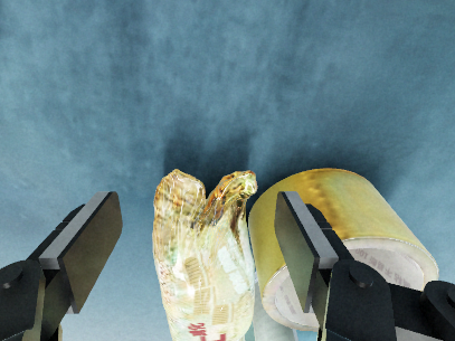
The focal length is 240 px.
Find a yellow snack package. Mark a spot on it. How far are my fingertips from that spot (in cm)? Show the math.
Where the fingertips would meet: at (197, 211), depth ≈ 10.3 cm
Yellow snack package: at (199, 271), depth ≈ 12.1 cm
Ahead = object depth - fingertip depth = 12.1 - 10.3 = 1.8 cm
Right of the fingertips ≈ -0.1 cm
Down from the fingertips ≈ 3.7 cm
Distance = √(ahead² + right² + down²) = √(1.8² + (-0.1)² + 3.7²) = 4.1 cm
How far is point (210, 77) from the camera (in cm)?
12.2
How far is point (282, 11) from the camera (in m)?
0.11
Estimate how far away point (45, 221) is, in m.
0.17
